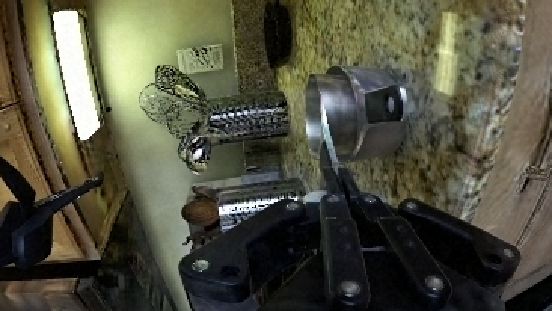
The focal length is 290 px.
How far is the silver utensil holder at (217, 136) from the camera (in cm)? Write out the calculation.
Real size ≈ 11.1 cm
Edges: (245, 93), (251, 141)
Size in the image = √((251 − 245)² + (141 − 93)²) = 48 px
Depth = focal length × real size / size in the image = 290 × 11.1 / 48 = 67.1 cm
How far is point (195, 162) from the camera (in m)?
0.526
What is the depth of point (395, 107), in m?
0.141
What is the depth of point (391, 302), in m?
0.074
